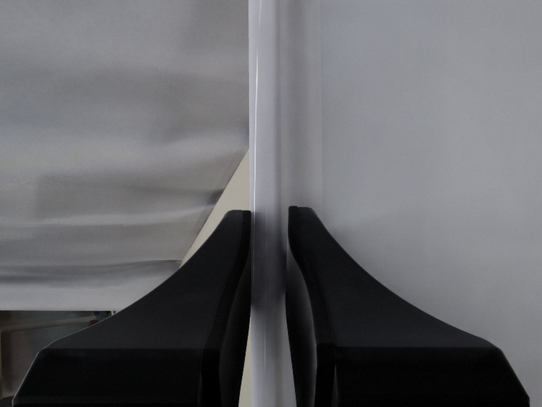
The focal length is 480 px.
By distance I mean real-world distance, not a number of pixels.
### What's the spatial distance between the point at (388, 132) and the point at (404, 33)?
~3.0 cm

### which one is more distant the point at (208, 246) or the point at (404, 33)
the point at (404, 33)

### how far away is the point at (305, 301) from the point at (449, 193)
~8.2 cm

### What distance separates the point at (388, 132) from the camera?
~14.3 cm

